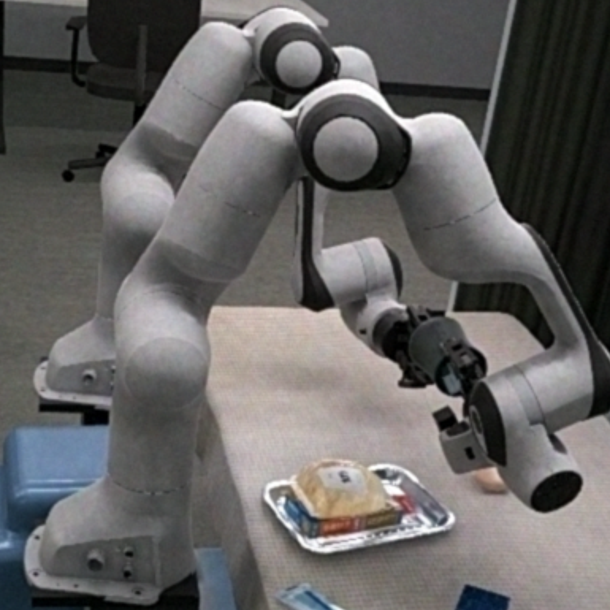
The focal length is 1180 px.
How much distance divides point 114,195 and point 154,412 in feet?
1.685

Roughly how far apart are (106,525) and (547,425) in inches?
21.81

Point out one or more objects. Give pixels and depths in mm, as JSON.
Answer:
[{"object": "metal tray", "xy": [430, 525], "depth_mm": 1720}]

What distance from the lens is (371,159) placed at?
123.6 centimetres

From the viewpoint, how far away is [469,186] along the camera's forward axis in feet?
4.265

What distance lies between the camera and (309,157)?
1243 mm

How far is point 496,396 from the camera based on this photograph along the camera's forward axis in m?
1.387

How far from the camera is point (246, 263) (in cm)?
136.2

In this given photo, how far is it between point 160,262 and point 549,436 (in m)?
0.519

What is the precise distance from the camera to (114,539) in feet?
4.759

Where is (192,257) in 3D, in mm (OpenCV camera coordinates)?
(-127, -53, 1330)

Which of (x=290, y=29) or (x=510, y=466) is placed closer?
(x=510, y=466)

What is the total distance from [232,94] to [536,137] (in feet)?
3.439

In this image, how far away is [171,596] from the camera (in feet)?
4.835

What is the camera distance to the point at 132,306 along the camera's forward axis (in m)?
1.377

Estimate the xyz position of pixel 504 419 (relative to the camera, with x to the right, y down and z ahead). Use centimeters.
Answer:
(23.5, 13.4, 138.1)

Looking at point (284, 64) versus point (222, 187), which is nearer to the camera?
point (222, 187)

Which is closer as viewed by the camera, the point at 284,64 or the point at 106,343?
the point at 284,64
